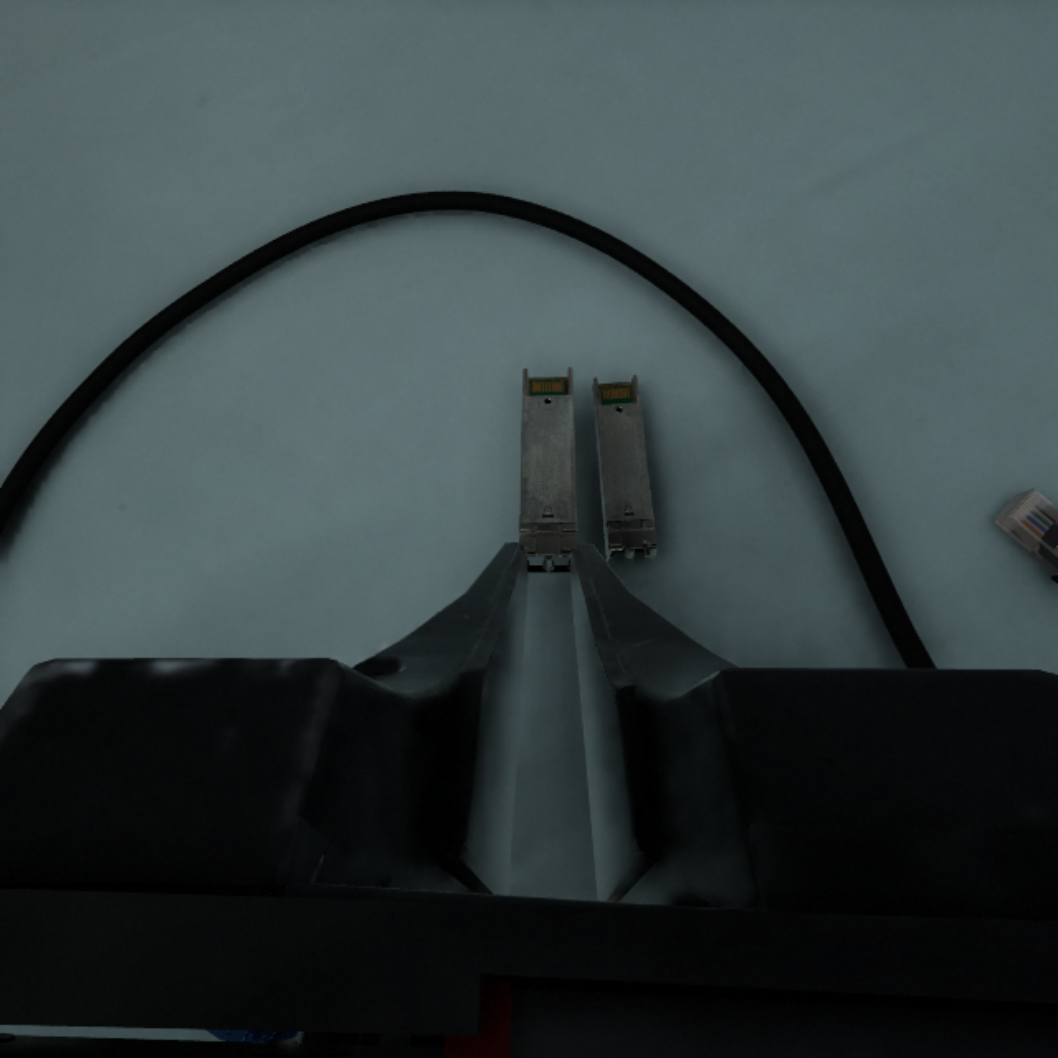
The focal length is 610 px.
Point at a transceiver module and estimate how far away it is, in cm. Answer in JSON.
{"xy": [551, 501], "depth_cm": 14.8}
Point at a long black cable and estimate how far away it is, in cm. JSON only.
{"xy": [220, 281], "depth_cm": 20.8}
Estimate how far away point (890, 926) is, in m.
0.03
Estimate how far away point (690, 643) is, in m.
0.09
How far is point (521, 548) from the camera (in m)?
0.14
